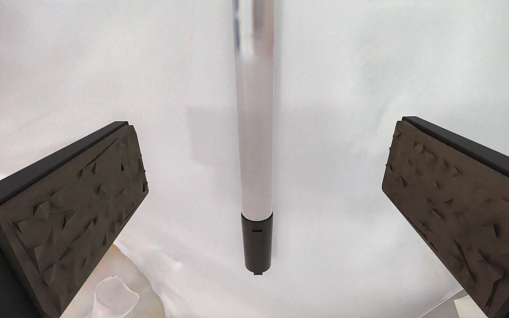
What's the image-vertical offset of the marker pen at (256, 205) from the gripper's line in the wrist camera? Down: 3.3 cm.
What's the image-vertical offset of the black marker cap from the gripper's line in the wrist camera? Down: 6.7 cm.
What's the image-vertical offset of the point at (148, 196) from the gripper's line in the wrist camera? Down: 3.7 cm.
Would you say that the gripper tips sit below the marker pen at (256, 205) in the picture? No.
